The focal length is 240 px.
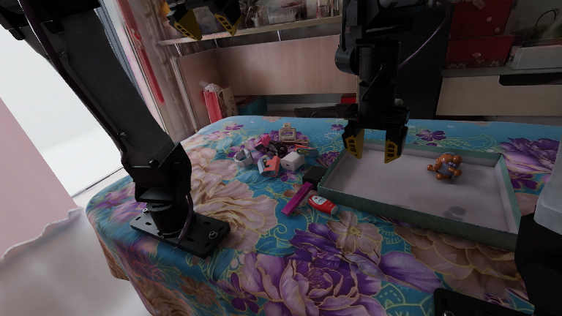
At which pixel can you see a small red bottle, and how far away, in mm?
[319,201], 438 mm

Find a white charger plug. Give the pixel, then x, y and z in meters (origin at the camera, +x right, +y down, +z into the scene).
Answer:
[293, 159], at (0.029, 0.003, 0.570)

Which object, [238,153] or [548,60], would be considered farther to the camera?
[548,60]

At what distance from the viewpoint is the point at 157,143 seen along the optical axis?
0.35 meters

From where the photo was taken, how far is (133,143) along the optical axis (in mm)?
326

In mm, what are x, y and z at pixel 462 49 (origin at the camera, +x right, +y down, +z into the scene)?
(1097, -658, 1428)

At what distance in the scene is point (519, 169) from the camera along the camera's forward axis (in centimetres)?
47.3

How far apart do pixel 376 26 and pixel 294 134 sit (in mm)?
416

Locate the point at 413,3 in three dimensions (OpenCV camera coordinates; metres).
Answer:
(0.167, -0.194, 0.296)

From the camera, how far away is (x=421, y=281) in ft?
1.00

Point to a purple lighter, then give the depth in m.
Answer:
[298,198], 0.448 m

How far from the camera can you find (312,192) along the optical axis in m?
0.49

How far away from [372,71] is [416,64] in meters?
1.26

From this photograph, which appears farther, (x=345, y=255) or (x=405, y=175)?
(x=405, y=175)

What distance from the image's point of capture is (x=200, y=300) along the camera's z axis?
41.5 centimetres

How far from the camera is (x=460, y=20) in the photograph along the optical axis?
4.548 ft

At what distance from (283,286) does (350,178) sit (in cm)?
27.3

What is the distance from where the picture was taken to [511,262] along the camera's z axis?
310 mm

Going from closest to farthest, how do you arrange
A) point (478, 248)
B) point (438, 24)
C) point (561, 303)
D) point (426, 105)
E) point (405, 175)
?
point (561, 303), point (478, 248), point (405, 175), point (438, 24), point (426, 105)

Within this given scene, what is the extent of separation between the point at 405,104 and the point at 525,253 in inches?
57.93
